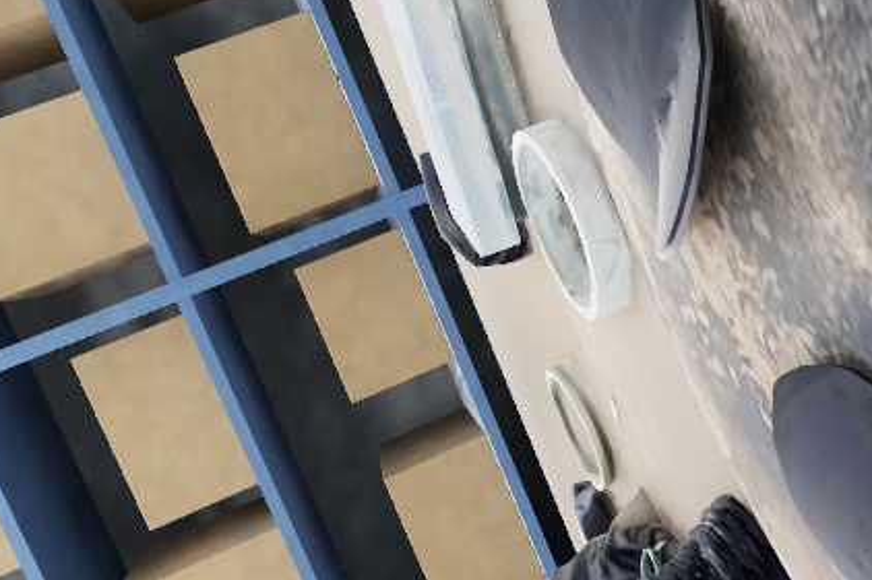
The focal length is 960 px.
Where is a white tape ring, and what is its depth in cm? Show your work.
Pixel: (552, 149)
Endpoints: (536, 123), (611, 311)
Size in the image = √((611 - 536)² + (311 - 123)²) = 202 px
Physical size ≈ 8.7 cm
Depth = focal length × physical size / size in the image = 960 × 8.7 / 202 = 41.3 cm
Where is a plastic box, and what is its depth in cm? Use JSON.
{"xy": [455, 3], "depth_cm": 42.8}
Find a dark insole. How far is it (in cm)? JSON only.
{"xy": [654, 67], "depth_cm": 23.9}
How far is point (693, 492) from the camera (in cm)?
45.9
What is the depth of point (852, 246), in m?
0.190
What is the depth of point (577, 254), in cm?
46.8
